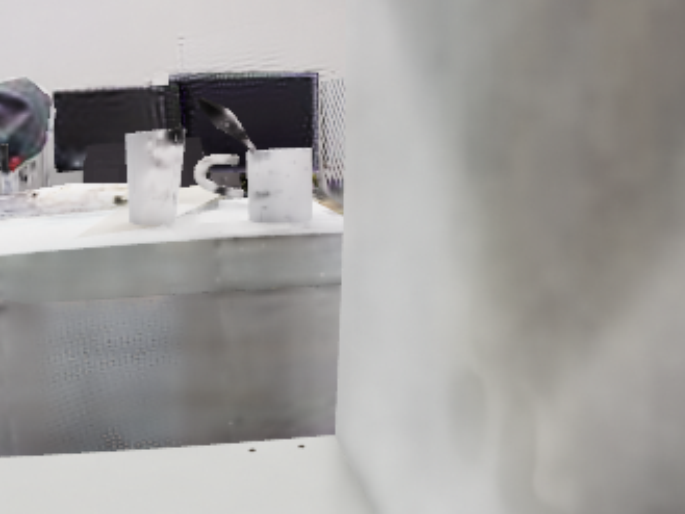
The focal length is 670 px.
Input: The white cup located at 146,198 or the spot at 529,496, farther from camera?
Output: The white cup located at 146,198 lies farther out.
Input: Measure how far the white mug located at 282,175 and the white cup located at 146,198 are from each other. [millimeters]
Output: Best guess: 141 millimetres.
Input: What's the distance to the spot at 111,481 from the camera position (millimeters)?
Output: Maybe 365 millimetres.
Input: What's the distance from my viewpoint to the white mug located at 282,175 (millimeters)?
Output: 657 millimetres, roughly.
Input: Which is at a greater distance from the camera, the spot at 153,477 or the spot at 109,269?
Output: The spot at 109,269 is further away.
